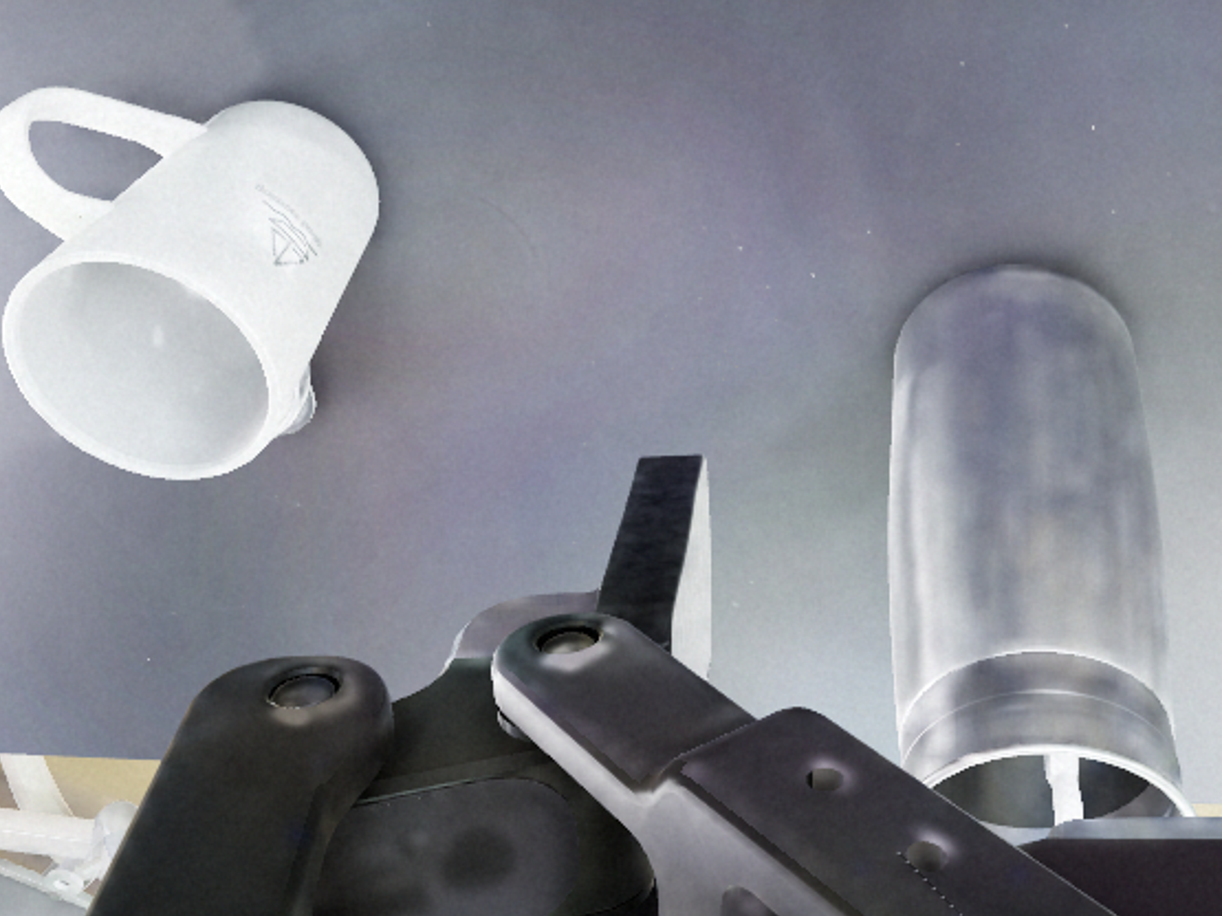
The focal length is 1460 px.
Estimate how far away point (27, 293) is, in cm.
43.9
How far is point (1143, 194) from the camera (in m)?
0.535
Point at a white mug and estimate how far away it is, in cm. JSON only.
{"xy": [221, 223], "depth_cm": 45.7}
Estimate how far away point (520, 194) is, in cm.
55.1
